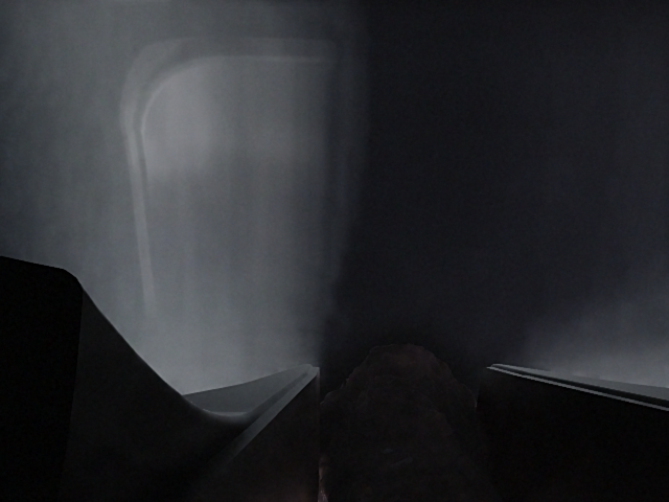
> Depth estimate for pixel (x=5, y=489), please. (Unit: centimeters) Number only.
3.8
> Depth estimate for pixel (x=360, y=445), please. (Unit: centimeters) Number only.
9.0
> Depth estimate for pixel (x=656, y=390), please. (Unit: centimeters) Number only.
6.0
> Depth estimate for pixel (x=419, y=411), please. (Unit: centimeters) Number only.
9.2
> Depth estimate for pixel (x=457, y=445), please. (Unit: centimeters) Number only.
8.6
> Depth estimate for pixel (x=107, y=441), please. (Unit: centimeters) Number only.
1.9
